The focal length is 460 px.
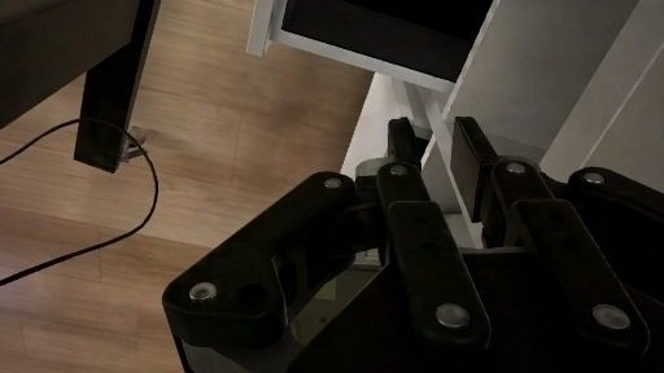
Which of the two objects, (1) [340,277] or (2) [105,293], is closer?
(1) [340,277]

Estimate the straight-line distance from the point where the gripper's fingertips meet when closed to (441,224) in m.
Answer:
0.078

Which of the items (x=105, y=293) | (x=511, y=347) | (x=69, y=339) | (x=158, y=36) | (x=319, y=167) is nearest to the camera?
(x=511, y=347)

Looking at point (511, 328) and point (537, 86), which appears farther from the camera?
point (537, 86)

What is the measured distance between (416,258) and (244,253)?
0.119ft

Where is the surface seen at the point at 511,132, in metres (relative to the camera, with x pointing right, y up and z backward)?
(0.168, 0.050, -0.430)

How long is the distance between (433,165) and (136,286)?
0.907m

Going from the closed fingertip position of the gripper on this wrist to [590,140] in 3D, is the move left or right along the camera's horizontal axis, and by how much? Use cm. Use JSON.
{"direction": "right", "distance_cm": 8.1}

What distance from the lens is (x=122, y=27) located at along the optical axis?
1.985 ft

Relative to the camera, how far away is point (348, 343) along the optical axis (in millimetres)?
80

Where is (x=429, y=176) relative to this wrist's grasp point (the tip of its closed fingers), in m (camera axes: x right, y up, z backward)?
(0.062, -0.007, -0.288)

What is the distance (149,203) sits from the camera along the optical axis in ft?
3.193

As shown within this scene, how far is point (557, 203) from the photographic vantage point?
102 mm

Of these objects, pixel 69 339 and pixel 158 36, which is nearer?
pixel 158 36

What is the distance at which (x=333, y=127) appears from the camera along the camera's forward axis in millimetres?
867

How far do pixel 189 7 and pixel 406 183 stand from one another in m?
0.748

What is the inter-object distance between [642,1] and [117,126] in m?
0.710

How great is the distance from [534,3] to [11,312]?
4.420 feet

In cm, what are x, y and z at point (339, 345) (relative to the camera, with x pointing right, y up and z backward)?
(0.1, -2.8, -8.0)

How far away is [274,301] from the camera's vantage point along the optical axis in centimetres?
8.6

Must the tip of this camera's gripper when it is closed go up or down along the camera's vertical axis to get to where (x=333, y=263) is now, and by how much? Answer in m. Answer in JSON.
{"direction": "down", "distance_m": 0.039}

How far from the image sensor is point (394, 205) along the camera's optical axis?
104mm

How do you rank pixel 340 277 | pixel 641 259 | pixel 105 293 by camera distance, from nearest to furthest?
pixel 641 259, pixel 340 277, pixel 105 293

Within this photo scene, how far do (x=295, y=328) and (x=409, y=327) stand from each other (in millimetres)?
506

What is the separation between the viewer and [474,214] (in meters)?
0.142

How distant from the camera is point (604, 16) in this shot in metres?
0.372

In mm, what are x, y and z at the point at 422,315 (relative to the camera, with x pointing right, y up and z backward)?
(15, -21, -76)
